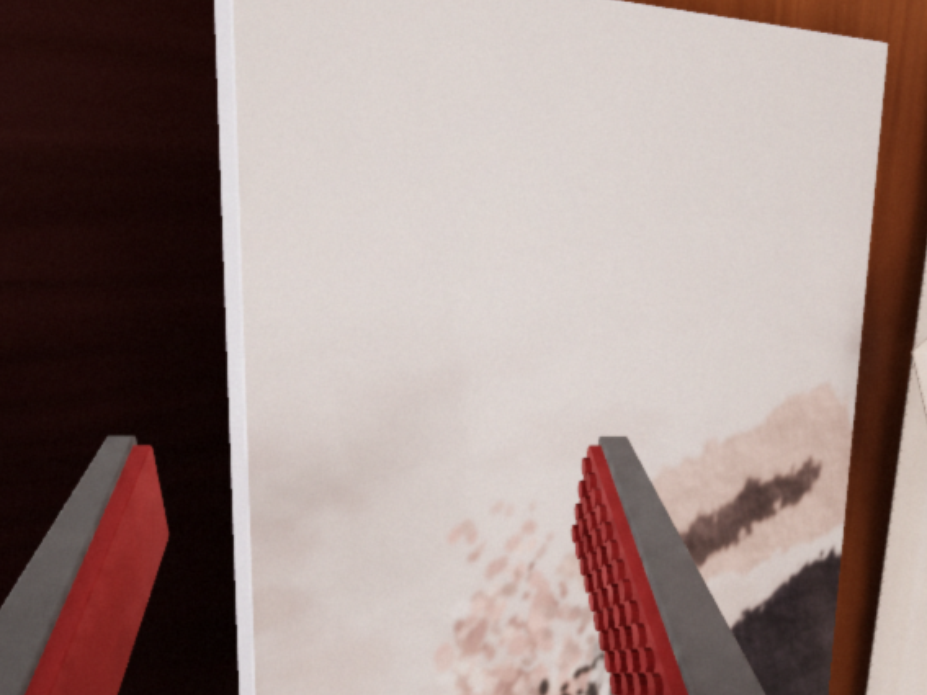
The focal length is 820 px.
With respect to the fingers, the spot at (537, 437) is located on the right.
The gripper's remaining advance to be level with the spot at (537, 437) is 46 mm.
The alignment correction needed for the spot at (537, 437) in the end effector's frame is 41 mm to the right and 29 mm down.
